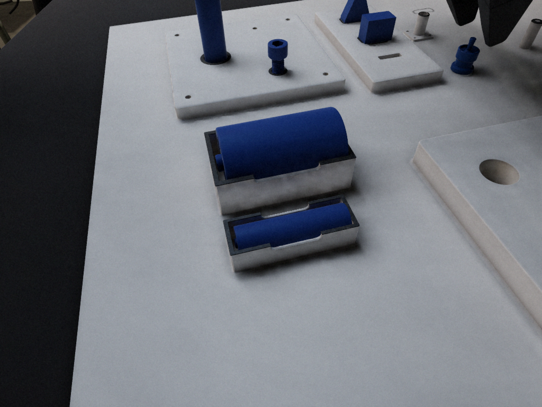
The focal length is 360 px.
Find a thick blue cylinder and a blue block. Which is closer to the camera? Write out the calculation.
Thick blue cylinder: pixel (243, 156), depth: about 15.7 cm
Blue block: pixel (376, 23), depth: about 25.2 cm
Compare the depths: 15.7 < 25.2
Closer to the camera: thick blue cylinder
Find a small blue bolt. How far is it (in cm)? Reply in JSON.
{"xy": [277, 53], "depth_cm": 22.5}
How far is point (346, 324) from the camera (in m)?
0.135
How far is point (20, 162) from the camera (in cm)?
21.2
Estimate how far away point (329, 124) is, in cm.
16.3
